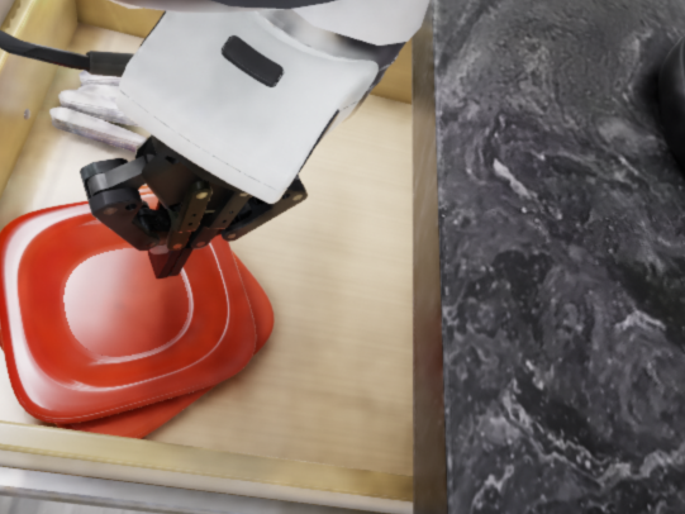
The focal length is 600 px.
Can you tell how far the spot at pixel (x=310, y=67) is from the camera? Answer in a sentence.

The camera is 204 millimeters from the spot at pixel (x=310, y=67).

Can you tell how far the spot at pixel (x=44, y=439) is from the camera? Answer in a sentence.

The camera is 274 millimeters from the spot at pixel (x=44, y=439).

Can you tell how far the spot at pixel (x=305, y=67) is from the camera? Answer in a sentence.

The camera is 203 millimeters from the spot at pixel (x=305, y=67).

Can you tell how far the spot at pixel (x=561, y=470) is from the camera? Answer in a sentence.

The camera is 259 millimeters from the spot at pixel (x=561, y=470).

